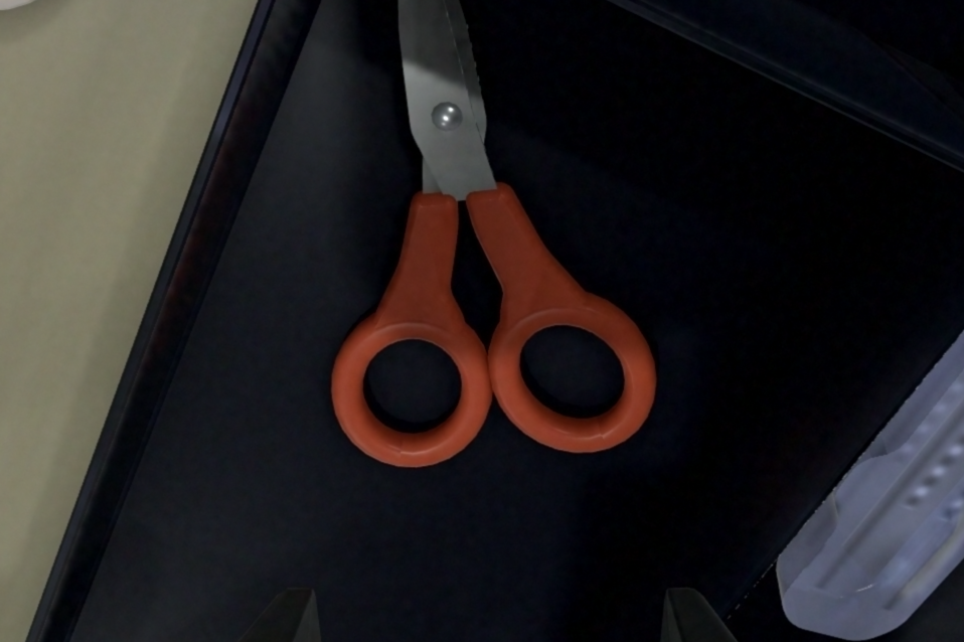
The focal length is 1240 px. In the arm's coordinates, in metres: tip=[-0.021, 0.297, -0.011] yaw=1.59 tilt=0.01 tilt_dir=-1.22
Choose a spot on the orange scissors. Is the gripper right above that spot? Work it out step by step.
Orange scissors: pixel (442, 52)
Going straight down, the gripper lands at: (504, 288)
Offset right in the picture ≈ -0.007 m
Offset up in the picture ≈ 0.035 m
Picture right, in the arm's axes = (cos(yaw), sin(yaw)) = (cos(1.59), sin(1.59)) = (-0.019, 1.000)
Picture up, in the arm's axes = (-sin(yaw), cos(yaw)) = (-1.000, -0.019)
Move = offset right × picture right + offset up × picture up = -0.007 × (-0.019, 1.000) + 0.035 × (-1.000, -0.019) = (-0.035, -0.008) m
New position = tip + move = (-0.021, 0.297) + (-0.035, -0.008) = (-0.056, 0.289) m
Length of the move = √((-0.035)² + (-0.008)²) = 0.036 m
Lined up (within 0.02 m)? 0.036 ≥ 0.02, so no
